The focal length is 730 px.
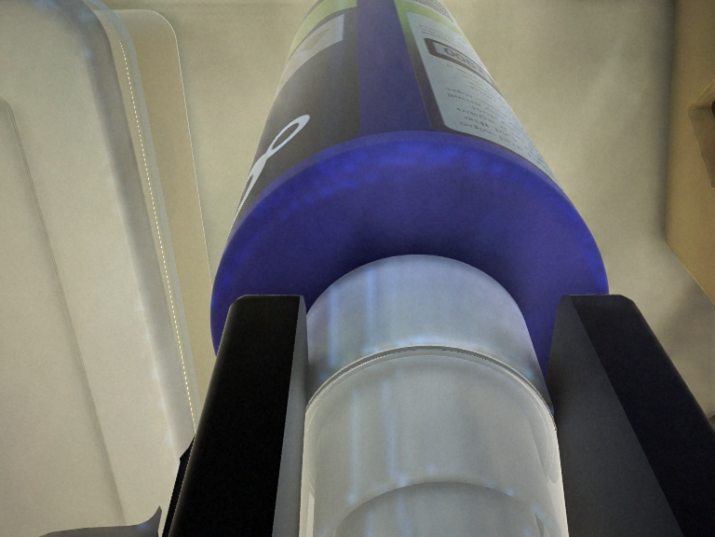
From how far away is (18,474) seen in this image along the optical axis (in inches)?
9.07

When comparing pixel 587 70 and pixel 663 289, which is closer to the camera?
pixel 587 70

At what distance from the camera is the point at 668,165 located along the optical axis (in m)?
0.313

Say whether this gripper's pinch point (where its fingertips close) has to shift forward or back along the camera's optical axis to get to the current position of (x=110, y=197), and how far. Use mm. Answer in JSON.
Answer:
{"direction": "forward", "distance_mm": 109}

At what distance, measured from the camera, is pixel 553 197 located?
0.083 meters

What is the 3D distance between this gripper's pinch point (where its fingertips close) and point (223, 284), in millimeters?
27

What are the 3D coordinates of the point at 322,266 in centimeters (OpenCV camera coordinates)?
(-0.4, 0.0, 8.3)

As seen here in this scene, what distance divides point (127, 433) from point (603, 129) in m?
0.222

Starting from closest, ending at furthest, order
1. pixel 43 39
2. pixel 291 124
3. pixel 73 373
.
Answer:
pixel 291 124
pixel 43 39
pixel 73 373

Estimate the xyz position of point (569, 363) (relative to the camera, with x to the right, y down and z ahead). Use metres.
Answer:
(0.019, 0.009, 0.067)

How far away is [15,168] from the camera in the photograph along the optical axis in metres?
0.185

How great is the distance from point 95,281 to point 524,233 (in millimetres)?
143

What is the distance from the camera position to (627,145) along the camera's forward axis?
312mm

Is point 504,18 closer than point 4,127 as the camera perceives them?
No

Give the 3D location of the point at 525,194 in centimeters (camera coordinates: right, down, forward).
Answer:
(1.9, -0.8, 8.1)

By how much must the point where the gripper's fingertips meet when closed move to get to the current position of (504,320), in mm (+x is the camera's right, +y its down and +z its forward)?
(8, -5, 1)

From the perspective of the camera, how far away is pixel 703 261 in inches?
11.34

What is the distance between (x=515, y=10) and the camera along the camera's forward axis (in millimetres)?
287

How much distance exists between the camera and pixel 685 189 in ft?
0.975

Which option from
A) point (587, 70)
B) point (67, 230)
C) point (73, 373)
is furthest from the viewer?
point (587, 70)

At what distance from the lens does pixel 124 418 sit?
215 mm

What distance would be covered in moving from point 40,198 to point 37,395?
2.56 inches

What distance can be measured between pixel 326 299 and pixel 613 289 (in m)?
0.291

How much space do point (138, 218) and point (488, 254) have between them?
0.434ft

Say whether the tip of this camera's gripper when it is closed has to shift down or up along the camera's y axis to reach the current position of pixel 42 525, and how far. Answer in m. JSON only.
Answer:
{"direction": "down", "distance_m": 0.074}

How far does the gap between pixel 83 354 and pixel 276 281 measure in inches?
5.52
